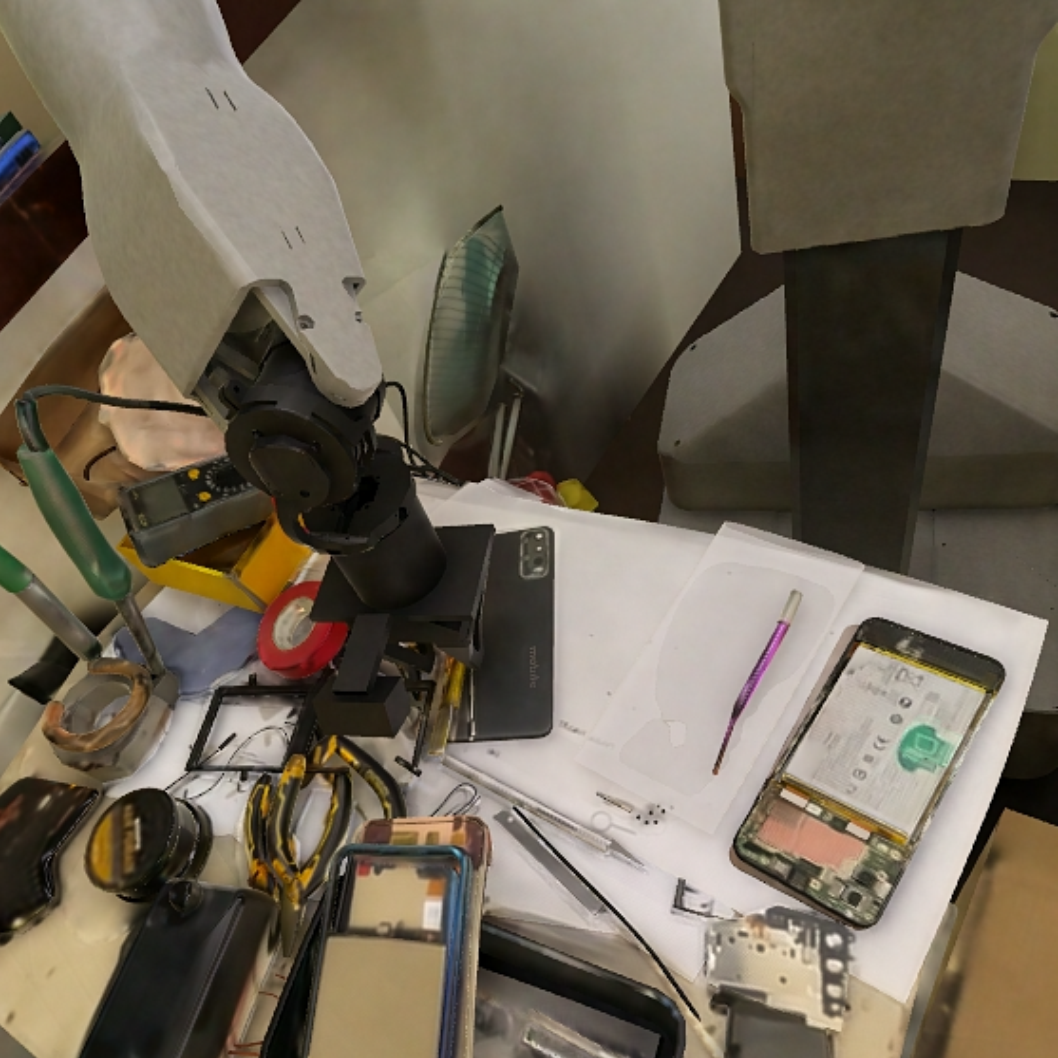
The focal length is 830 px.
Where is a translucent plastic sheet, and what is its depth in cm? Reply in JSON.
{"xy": [682, 701], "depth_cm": 48.5}
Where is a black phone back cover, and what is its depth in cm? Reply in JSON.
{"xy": [525, 570], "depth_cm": 58.6}
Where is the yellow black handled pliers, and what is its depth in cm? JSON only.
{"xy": [378, 777], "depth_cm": 52.9}
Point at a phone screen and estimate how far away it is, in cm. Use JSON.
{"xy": [399, 1053], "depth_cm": 38.1}
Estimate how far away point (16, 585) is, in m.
0.553
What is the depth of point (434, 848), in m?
0.425
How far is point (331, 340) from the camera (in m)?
0.355
